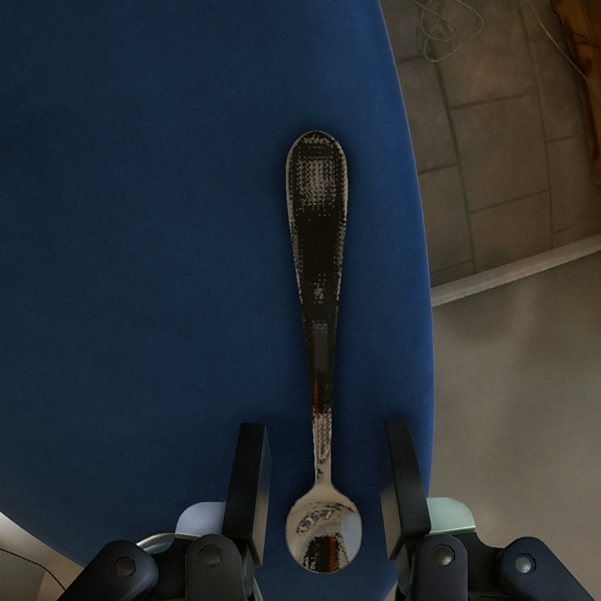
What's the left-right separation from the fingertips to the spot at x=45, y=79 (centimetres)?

Left by 6.9 centimetres

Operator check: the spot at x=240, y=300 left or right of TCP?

Left

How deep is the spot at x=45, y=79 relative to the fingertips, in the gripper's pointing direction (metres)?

0.007 metres

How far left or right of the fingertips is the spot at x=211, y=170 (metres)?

Left by 0.026 metres

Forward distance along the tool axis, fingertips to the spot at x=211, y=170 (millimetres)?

7 millimetres

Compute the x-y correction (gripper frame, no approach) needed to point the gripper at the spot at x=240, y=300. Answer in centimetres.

Left by 2.2 centimetres, up by 4.5 centimetres

